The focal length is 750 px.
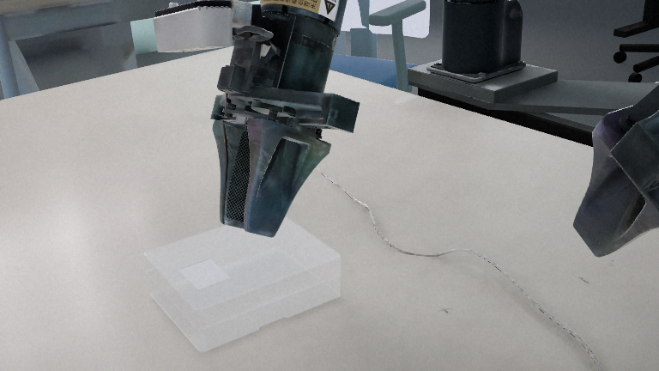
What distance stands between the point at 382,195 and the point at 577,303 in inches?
8.50

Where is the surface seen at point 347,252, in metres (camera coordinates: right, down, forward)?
(0.014, 0.052, 0.580)

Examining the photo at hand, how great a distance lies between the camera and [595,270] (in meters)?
0.54

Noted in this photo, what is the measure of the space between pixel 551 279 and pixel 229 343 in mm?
229

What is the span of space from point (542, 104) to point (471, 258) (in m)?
0.33

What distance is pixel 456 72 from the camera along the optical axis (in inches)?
34.84

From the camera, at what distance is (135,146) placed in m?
0.81

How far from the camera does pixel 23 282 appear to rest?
56.0cm

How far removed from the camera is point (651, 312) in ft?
1.61

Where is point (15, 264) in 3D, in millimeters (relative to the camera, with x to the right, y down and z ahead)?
(-244, 61, 586)

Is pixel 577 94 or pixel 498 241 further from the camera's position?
pixel 577 94

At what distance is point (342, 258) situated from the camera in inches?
22.55

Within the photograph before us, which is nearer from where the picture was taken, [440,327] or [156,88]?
[440,327]

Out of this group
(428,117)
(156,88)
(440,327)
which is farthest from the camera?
(156,88)

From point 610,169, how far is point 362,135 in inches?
19.08

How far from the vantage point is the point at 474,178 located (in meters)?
0.69

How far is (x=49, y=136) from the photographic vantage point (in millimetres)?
848
